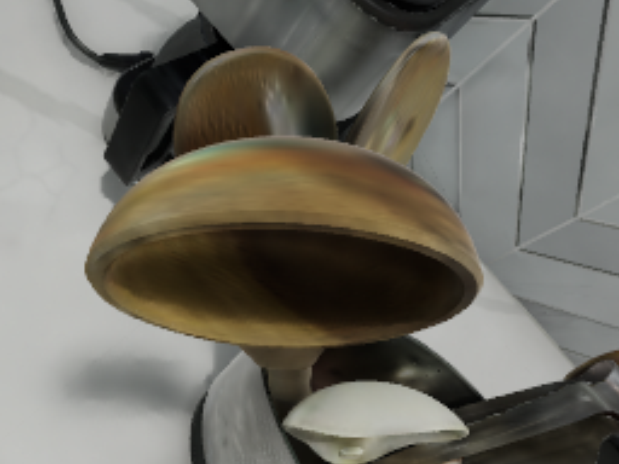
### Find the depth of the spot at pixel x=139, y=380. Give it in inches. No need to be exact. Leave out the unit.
15

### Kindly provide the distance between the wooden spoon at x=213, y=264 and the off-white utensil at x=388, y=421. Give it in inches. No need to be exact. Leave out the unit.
5

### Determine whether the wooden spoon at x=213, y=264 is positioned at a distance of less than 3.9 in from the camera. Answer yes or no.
No

